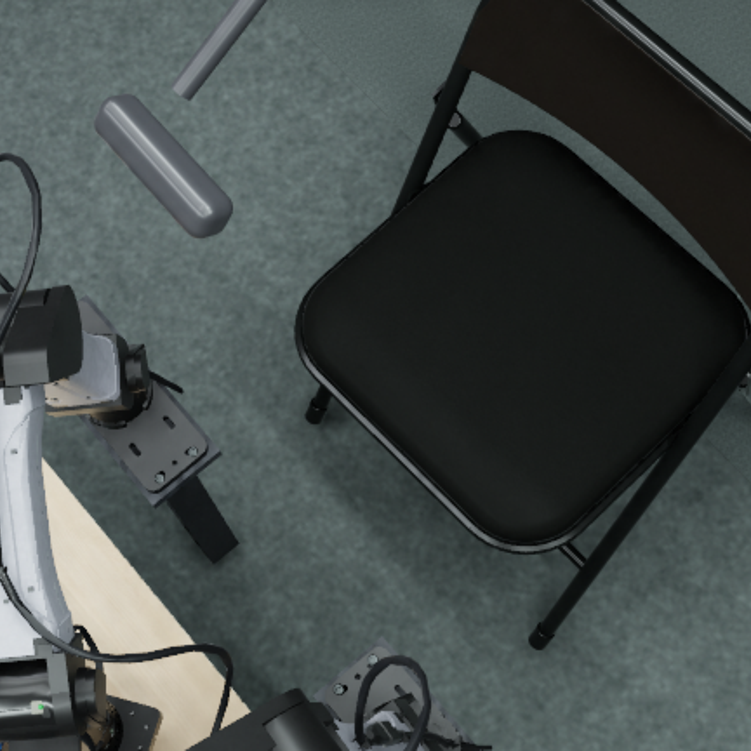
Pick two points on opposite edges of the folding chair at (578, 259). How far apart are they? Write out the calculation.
Actual size ≈ 50.0 cm
Opposite edges: (387, 450), (738, 102)
Size in the image = √((738 − 387)² + (450 − 102)²) = 494 px
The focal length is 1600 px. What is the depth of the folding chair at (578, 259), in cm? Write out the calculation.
Depth = focal length × actual size / size in the image = 1600 × 50.0 / 494 = 161.9 cm
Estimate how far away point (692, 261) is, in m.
1.70
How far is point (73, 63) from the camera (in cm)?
231.0
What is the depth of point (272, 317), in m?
2.15
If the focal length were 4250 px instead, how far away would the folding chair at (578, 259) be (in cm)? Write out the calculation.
Depth = focal length × actual size / size in the image = 4250 × 50.0 / 494 = 430.2 cm
